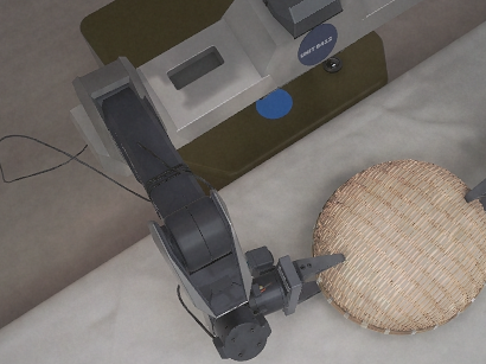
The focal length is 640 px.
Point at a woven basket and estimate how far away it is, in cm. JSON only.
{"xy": [428, 237], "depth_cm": 90.1}
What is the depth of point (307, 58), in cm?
104.9
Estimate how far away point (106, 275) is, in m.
1.047
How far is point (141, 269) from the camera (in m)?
1.045
